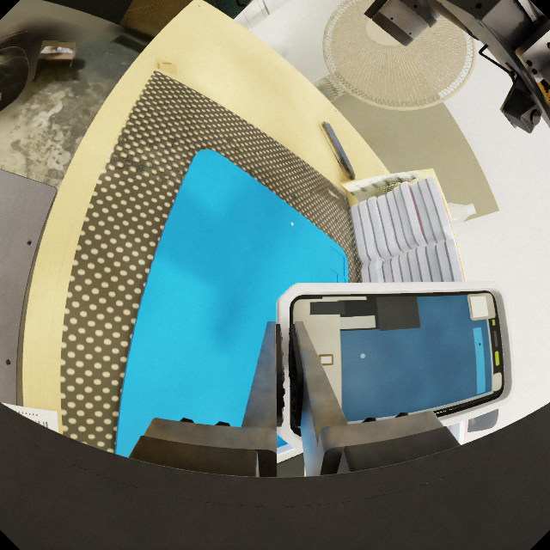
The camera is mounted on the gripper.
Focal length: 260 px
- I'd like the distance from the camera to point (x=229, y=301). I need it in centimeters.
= 16.5
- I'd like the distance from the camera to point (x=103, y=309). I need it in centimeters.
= 11.0
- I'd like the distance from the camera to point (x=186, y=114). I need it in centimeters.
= 17.5
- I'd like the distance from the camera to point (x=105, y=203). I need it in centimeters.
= 12.0
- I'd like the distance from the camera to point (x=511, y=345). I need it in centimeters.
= 11.9
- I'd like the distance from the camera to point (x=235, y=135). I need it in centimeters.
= 21.3
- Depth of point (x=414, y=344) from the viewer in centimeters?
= 12.7
